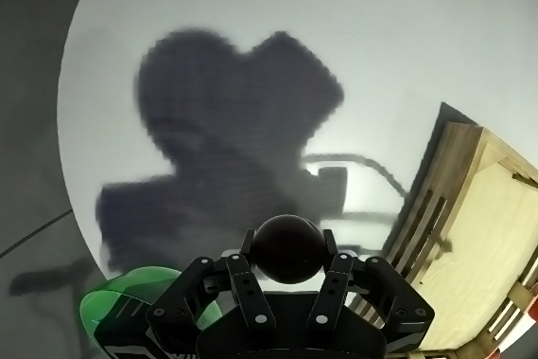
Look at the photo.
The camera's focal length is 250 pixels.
Measured against the claw, the wooden box located at (459, 226) lies right.
The forward offset of the wooden box located at (459, 226) from the gripper's fingertips along the gripper's axis is 2.2 cm.
